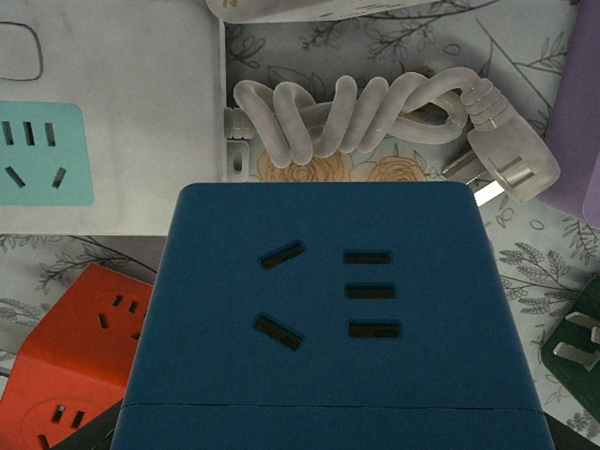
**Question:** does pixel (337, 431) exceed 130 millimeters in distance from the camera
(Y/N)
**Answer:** N.

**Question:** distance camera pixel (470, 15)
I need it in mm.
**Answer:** 159

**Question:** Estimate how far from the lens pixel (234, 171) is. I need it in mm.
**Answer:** 170

